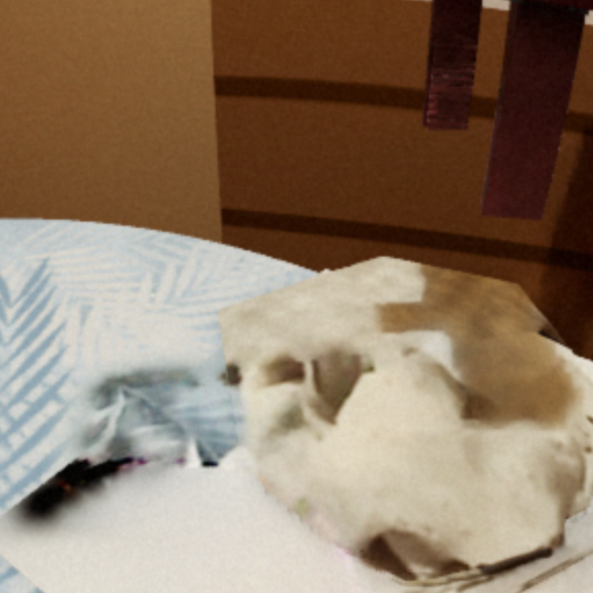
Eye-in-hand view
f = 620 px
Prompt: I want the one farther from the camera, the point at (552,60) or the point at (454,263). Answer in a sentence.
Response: For the point at (552,60) versus the point at (454,263), the deeper object is the point at (454,263).

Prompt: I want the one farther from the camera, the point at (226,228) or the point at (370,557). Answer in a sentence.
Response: For the point at (226,228) versus the point at (370,557), the deeper object is the point at (226,228).

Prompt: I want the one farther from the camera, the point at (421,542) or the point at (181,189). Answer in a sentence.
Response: For the point at (421,542) versus the point at (181,189), the deeper object is the point at (181,189).

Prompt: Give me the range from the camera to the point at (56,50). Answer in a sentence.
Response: In camera coordinates, the point at (56,50) has a depth of 169.0 cm.

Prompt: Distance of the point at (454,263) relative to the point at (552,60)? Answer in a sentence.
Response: Measured point to point, the point at (552,60) and the point at (454,263) are 75.8 cm apart.

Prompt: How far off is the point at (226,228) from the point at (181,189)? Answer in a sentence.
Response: A string stretched from the point at (181,189) to the point at (226,228) would measure 96.7 cm.

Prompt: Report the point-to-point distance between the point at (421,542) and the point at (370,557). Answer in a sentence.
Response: The point at (370,557) lies at a distance from the point at (421,542) of about 2.2 cm.

